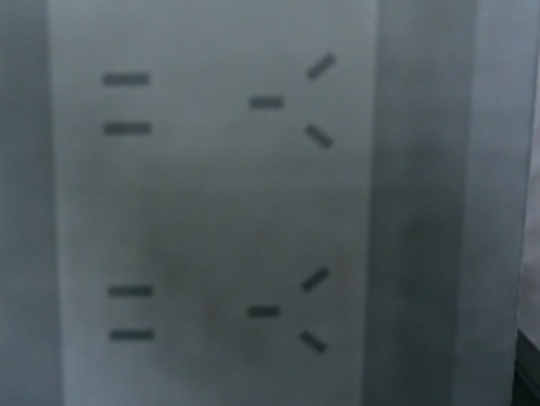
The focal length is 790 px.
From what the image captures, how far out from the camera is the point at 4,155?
0.097 meters

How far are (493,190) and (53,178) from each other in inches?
2.17

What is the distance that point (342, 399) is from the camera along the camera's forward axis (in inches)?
4.18

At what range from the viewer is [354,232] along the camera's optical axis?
0.101 metres

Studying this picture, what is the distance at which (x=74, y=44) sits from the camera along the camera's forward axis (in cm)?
9.3

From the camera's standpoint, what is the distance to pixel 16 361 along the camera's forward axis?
0.104 m

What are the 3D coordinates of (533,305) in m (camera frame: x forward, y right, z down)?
(0.175, 0.057, 0.022)

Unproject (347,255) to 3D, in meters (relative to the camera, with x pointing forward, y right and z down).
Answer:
(0.101, 0.010, 0.007)

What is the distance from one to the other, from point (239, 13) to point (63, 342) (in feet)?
0.157

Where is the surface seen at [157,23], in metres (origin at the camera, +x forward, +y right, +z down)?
(0.093, -0.013, -0.021)

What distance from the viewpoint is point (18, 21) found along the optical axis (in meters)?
0.093

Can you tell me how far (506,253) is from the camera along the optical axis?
0.102m

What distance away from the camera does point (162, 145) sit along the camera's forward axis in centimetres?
9.7

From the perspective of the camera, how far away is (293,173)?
9.8 centimetres

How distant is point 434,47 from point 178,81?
0.103 ft

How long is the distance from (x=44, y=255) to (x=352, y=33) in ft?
0.155

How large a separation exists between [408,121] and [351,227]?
15 mm
